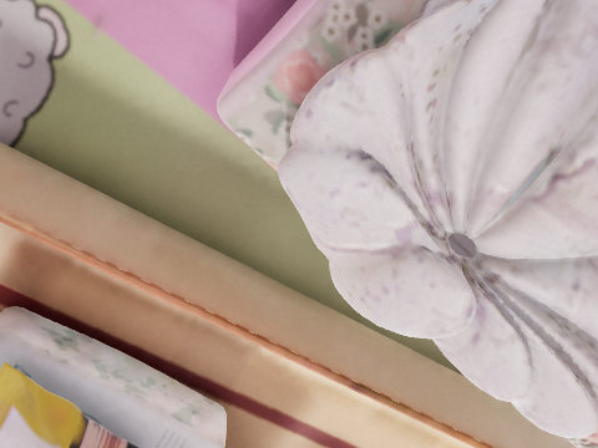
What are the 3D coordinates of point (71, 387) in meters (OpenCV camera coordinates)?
(-0.065, 0.047, 0.202)

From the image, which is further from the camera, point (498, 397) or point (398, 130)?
point (498, 397)

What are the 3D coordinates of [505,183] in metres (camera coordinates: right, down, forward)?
(0.037, -0.007, 0.126)

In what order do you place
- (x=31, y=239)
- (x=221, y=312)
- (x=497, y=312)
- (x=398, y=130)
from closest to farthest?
(x=398, y=130) → (x=497, y=312) → (x=221, y=312) → (x=31, y=239)

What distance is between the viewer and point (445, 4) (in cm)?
13.7

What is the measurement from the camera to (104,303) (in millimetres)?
220

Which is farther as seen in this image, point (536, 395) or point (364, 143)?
point (536, 395)

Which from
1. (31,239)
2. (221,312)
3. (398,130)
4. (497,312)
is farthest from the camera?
(31,239)

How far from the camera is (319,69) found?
0.141 meters

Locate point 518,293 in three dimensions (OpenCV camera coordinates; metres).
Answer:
(0.044, 0.014, 0.140)

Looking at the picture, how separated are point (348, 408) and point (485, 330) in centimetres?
10.9

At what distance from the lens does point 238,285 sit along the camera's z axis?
208 mm

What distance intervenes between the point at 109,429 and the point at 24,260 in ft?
0.186

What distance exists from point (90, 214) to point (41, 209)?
0.015 meters

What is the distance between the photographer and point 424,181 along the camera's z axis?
0.127 meters

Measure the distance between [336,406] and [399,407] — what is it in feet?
0.137

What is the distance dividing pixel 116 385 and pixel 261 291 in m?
0.050

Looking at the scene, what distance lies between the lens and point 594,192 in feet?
0.426

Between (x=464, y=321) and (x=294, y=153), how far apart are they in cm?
4.7

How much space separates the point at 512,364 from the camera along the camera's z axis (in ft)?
0.461

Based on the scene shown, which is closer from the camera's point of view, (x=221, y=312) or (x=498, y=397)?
(x=498, y=397)

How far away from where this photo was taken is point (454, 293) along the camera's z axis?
0.134m

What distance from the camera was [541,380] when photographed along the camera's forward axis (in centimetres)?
14.3
